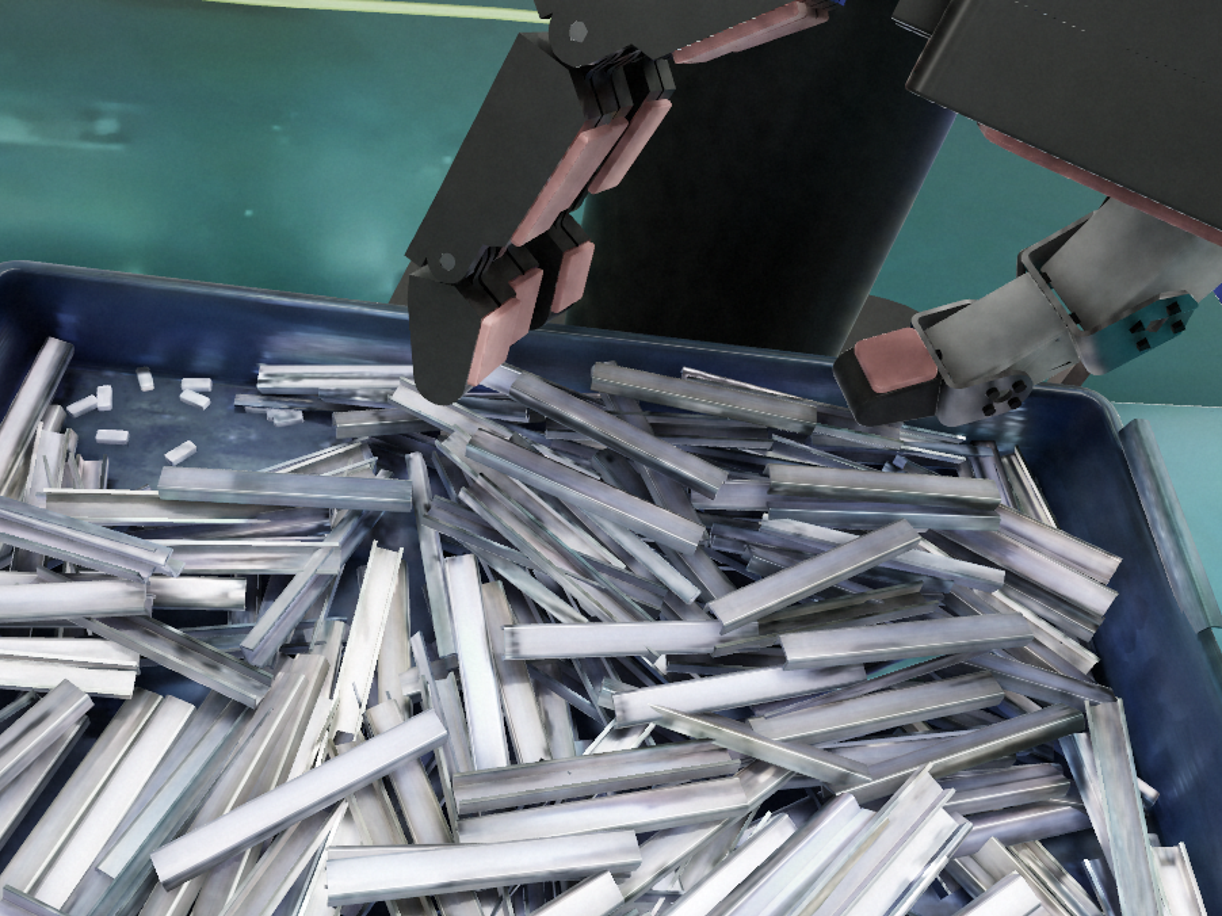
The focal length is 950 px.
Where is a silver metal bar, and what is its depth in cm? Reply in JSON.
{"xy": [717, 396], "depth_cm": 32.8}
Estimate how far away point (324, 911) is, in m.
0.251
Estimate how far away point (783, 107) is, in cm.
39.3
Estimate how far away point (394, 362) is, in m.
0.359
